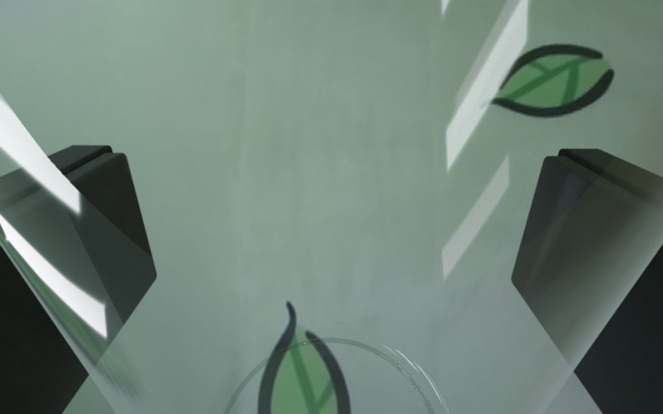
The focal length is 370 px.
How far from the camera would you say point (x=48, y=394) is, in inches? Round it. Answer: 2 inches
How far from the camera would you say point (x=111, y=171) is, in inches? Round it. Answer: 2 inches
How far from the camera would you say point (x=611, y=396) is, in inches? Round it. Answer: 2 inches
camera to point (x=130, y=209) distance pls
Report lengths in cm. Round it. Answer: 6 centimeters
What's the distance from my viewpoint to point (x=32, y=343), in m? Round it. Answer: 0.04 meters
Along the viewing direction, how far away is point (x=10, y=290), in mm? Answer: 40 millimeters
